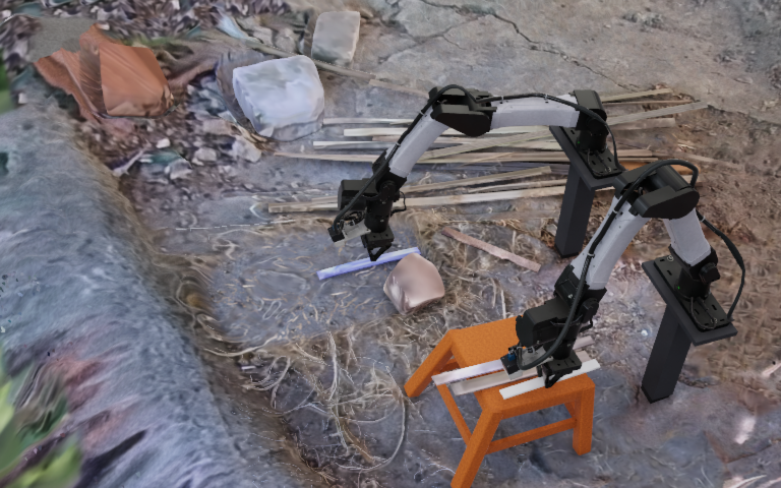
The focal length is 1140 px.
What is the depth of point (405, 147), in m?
2.499
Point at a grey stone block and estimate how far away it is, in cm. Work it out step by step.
Location: (344, 39)
Endpoints: (314, 31), (358, 41)
Size in pixels = √((358 − 314)² + (41 − 31)²) = 45 px
Real size ≈ 14.0 cm
Distance = focal length × real size / size in pixels = 1140 × 14.0 / 45 = 354.7 cm
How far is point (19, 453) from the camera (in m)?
2.570
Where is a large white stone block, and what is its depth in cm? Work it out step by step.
Location: (284, 82)
Endpoints: (242, 109), (323, 90)
Size in pixels = √((323 − 242)² + (109 − 90)²) = 83 px
Real size ≈ 22.9 cm
Distance = focal length × real size / size in pixels = 1140 × 22.9 / 83 = 314.5 cm
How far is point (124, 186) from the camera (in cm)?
294.8
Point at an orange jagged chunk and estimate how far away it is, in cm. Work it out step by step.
Location: (124, 85)
Endpoints: (100, 78), (165, 78)
Size in pixels = 165 − 100 = 65 px
Real size ≈ 17.5 cm
Distance = focal length × real size / size in pixels = 1140 × 17.5 / 65 = 306.9 cm
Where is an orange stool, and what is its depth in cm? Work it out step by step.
Location: (489, 419)
Endpoints: (461, 435), (592, 424)
Size in pixels = √((592 − 461)² + (435 − 424)²) = 131 px
Real size ≈ 27.9 cm
Distance = focal length × real size / size in pixels = 1140 × 27.9 / 131 = 242.8 cm
